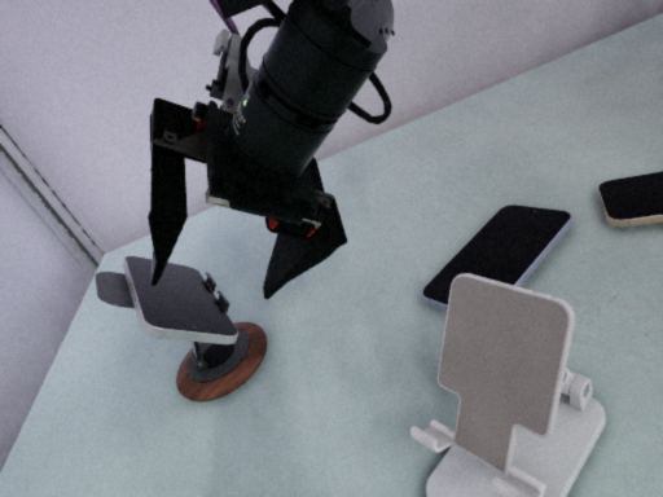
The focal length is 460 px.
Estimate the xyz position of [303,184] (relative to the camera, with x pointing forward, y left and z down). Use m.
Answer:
(0.318, 0.019, -0.044)

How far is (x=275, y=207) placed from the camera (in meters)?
0.295

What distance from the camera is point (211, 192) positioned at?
27.3 cm

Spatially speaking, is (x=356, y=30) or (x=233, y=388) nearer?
(x=356, y=30)

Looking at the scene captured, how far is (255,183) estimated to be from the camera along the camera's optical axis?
0.291 meters

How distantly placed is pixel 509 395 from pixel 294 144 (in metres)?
0.181

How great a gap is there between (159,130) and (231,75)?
0.238 ft

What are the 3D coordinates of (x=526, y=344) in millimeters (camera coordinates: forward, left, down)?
(217, -92, 46)

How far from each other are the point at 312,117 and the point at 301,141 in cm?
1.8

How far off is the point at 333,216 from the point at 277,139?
0.088m

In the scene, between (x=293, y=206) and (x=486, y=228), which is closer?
(x=293, y=206)

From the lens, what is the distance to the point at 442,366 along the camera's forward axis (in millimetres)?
254

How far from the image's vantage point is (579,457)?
0.253 metres

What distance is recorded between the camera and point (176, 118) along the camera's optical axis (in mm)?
316

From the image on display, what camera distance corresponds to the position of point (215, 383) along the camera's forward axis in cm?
40.8

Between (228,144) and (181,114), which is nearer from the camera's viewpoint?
(228,144)

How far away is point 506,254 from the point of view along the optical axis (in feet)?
1.321
